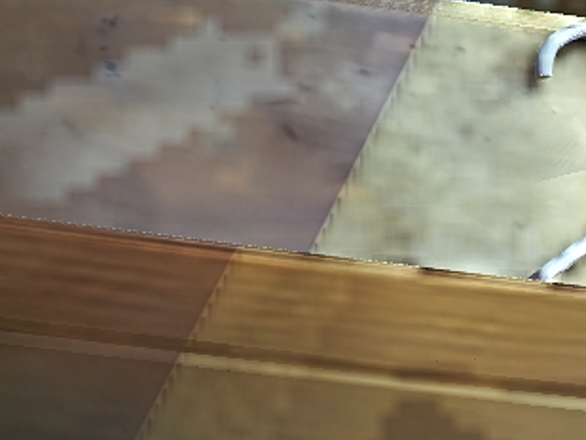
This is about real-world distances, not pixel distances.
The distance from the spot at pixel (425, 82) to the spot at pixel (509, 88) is 4.2 centimetres.
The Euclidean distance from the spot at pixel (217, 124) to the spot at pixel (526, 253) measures 15.9 centimetres.
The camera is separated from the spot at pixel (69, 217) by 87.1 centimetres.
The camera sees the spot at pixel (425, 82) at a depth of 92.6 centimetres.
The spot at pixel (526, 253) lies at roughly 89.7 centimetres from the camera.
